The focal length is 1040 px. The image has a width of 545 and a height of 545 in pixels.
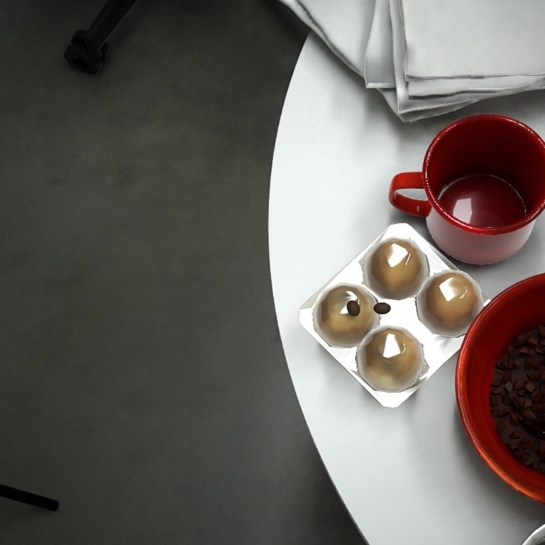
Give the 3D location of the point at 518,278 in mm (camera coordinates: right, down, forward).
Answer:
(183, 4, 776)

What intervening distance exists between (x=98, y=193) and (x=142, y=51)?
0.261 meters

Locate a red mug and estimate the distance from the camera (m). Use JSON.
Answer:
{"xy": [495, 155], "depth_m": 0.782}

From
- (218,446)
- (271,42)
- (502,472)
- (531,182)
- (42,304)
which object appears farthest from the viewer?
(271,42)

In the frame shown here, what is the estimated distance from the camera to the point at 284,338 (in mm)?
778

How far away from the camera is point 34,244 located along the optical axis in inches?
63.75

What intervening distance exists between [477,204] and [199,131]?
3.025ft

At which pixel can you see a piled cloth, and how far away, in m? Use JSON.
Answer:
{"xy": [465, 93], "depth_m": 0.776}

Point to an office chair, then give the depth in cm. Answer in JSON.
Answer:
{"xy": [76, 53], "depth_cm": 166.2}

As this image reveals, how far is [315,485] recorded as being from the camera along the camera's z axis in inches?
57.01

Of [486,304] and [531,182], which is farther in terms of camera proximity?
[531,182]

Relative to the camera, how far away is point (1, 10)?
1.780 meters

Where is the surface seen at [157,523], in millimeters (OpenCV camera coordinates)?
(-159, 349, 1451)

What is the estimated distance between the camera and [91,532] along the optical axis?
1456 millimetres

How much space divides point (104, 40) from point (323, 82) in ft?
2.893

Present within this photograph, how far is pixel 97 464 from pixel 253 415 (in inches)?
9.18

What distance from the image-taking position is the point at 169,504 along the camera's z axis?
4.785 ft

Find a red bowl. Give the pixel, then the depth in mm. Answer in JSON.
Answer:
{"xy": [473, 370], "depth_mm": 712}

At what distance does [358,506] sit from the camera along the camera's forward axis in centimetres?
73.0

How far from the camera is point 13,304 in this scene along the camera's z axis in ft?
5.209

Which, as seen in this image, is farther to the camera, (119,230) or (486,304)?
(119,230)
